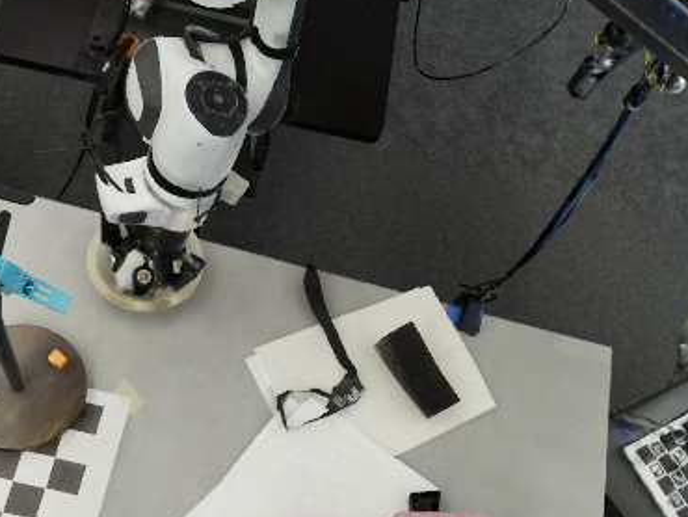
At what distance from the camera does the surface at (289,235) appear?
I'd estimate 7.1 ft.
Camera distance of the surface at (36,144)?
About 7.0 ft from the camera.
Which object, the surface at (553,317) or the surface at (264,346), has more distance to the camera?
It would be the surface at (553,317).
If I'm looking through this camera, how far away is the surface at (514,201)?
It's roughly 7.8 ft from the lens.
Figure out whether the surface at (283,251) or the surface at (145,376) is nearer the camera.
The surface at (145,376) is closer.
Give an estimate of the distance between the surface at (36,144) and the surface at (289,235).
Roughly 2.1 ft in a straight line.
